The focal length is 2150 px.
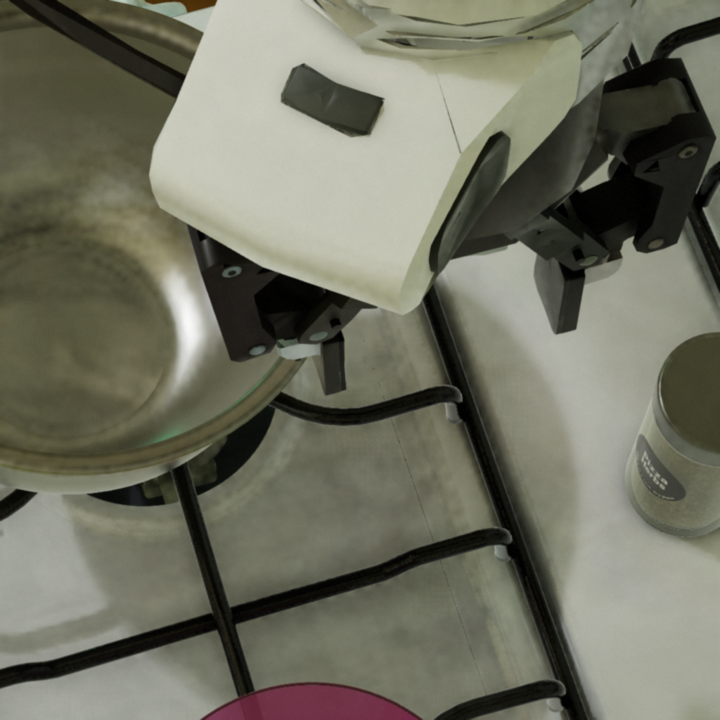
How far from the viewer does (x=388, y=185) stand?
1.452 ft

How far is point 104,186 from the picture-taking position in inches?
31.53

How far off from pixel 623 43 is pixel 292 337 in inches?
6.83

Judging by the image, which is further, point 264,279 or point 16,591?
point 16,591

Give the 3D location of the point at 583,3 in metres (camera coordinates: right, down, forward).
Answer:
(0.046, -0.074, 0.445)

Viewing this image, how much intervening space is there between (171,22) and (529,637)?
257mm

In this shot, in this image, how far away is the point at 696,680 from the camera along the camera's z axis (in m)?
0.770

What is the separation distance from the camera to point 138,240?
80.3cm

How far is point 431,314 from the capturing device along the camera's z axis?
2.702 ft

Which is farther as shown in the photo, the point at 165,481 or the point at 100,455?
the point at 165,481

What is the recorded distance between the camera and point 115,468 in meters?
0.671

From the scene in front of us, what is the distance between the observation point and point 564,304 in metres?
0.634

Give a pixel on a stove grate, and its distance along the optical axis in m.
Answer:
(465, 406), 0.808 m

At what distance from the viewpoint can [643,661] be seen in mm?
773

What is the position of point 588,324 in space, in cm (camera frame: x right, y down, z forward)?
(8.8, -1.4, 82.4)

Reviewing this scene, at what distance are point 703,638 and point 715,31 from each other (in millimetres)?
240

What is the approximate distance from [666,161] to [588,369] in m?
0.254
